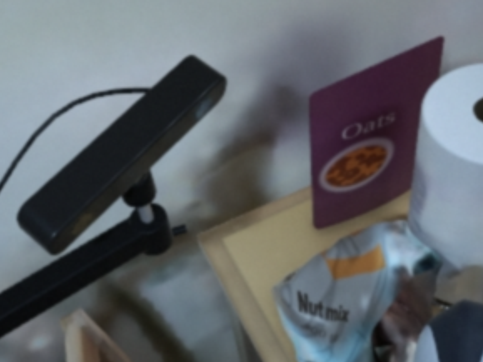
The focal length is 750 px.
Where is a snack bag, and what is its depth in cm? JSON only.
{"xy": [363, 284], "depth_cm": 85.9}
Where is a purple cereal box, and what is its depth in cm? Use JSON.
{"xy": [363, 112], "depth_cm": 89.5}
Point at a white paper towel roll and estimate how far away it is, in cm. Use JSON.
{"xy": [453, 186], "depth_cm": 77.1}
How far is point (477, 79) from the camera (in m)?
0.788
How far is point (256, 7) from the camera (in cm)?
92.3
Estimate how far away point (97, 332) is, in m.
0.939
